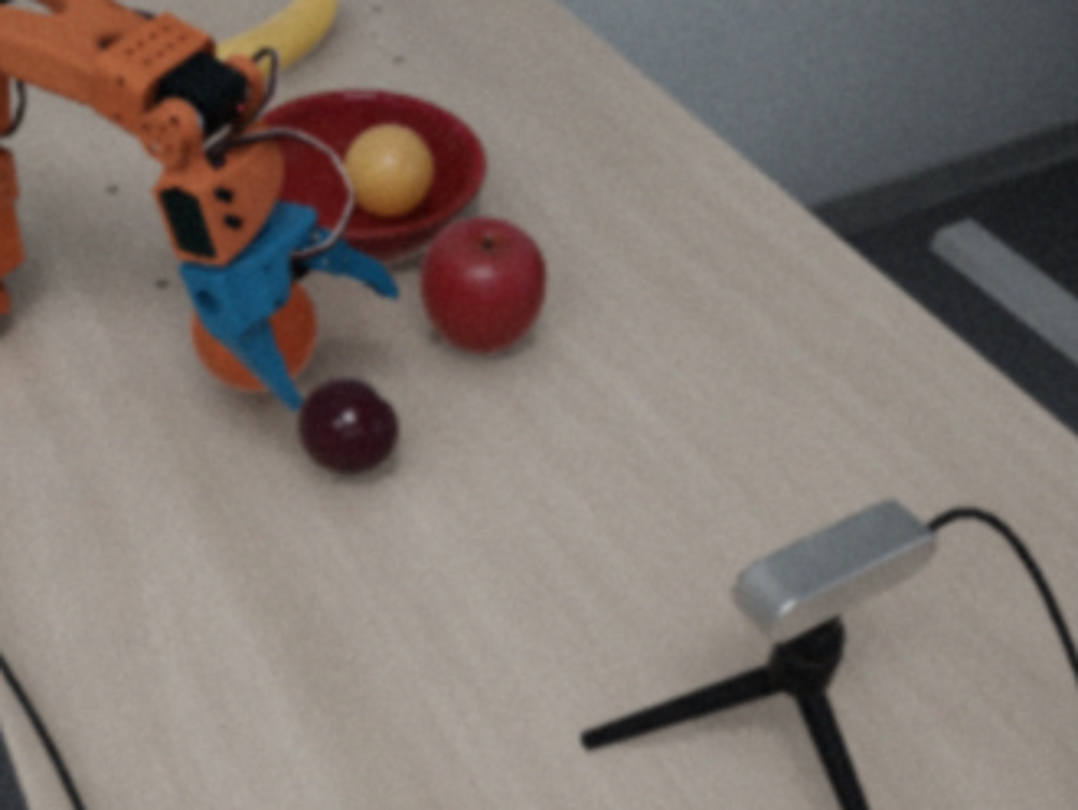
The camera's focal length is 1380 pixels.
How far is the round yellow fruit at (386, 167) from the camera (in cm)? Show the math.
Actual size: about 5.9 cm
Edges: (356, 137), (421, 202)
Apparent size = sqrt((421 - 356)^2 + (202 - 137)^2) = 92 px
Distance = focal length * actual size / apparent size = 1380 * 5.9 / 92 = 88.5 cm
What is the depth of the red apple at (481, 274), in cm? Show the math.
Actual size: about 8.0 cm
Edges: (481, 215), (481, 351)
Apparent size = 351 - 215 = 136 px
Distance = focal length * actual size / apparent size = 1380 * 8.0 / 136 = 81.2 cm
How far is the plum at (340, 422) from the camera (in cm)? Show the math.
Actual size: about 5.3 cm
Edges: (310, 392), (381, 463)
Apparent size = sqrt((381 - 310)^2 + (463 - 392)^2) = 100 px
Distance = focal length * actual size / apparent size = 1380 * 5.3 / 100 = 73.1 cm
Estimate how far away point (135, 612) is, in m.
0.69
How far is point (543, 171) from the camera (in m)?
0.98
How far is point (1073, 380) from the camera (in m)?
1.94
